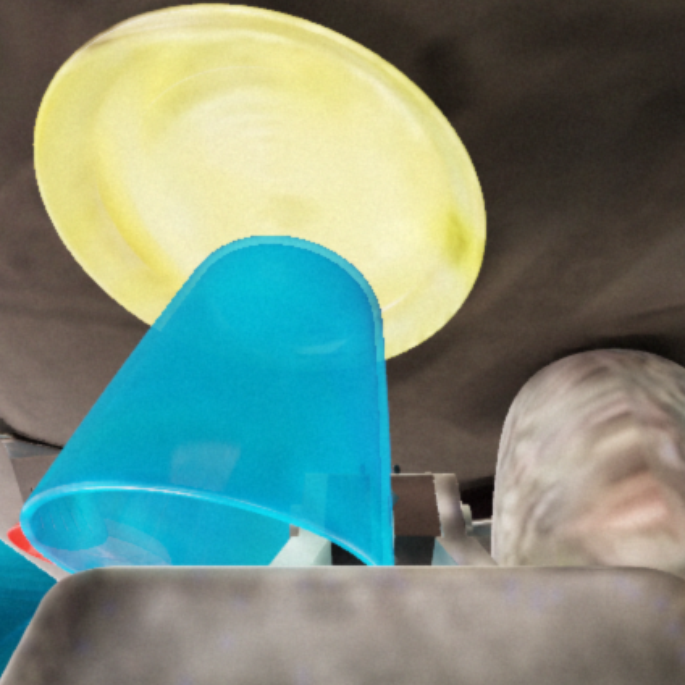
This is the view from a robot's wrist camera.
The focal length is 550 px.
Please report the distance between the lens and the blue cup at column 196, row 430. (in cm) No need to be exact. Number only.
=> 10
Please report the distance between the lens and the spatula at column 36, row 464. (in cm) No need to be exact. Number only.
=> 49
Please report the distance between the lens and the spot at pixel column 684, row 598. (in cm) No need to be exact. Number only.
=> 7
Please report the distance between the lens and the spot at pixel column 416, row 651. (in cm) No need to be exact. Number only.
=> 6
